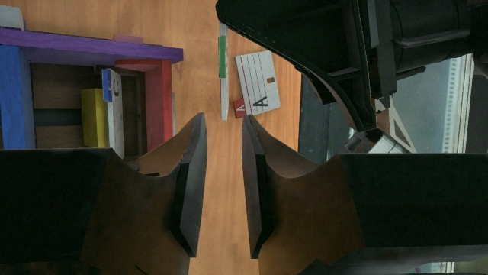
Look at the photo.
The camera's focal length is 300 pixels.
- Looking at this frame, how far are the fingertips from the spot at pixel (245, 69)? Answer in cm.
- 28.0 centimetres
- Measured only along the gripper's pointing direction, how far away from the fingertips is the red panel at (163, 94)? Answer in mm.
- 78 millimetres
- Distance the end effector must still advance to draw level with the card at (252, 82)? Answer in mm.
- 198 millimetres
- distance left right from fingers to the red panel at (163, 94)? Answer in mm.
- Left 56 millimetres
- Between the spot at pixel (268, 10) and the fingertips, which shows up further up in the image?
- The spot at pixel (268, 10)
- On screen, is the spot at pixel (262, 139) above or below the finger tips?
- Below
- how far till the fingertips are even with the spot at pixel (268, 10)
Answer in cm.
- 7.5 centimetres
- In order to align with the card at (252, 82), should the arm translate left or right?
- Right
